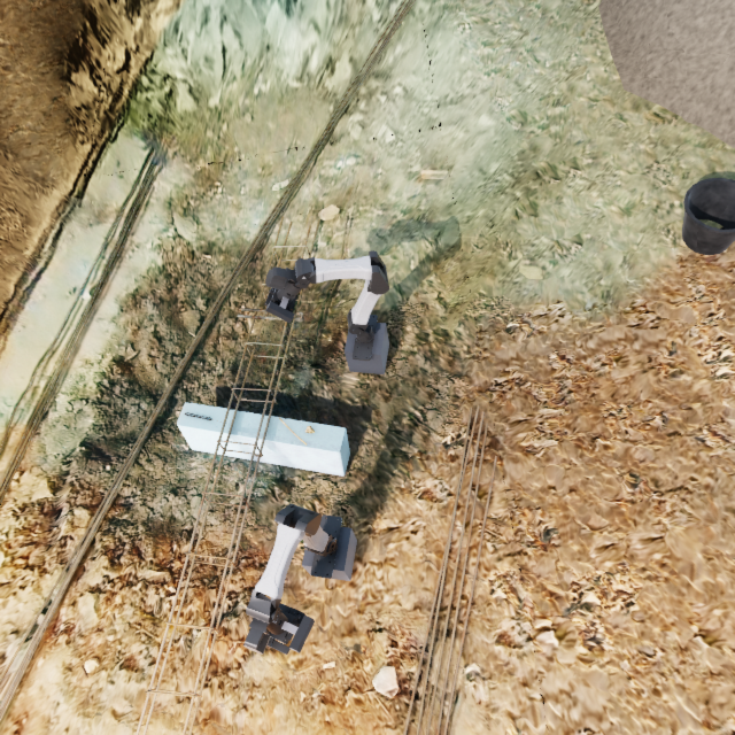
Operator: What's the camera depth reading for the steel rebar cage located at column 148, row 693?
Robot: approximately 6.3 feet
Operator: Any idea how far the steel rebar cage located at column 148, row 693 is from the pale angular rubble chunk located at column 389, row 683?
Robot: approximately 2.4 feet
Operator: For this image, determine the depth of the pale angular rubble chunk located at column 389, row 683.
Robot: approximately 7.0 feet
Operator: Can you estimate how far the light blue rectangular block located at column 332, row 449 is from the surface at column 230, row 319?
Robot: approximately 2.8 feet
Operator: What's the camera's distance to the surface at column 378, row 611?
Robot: approximately 7.3 feet
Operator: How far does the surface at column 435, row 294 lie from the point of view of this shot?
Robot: approximately 9.2 feet
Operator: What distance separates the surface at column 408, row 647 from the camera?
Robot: approximately 7.1 feet
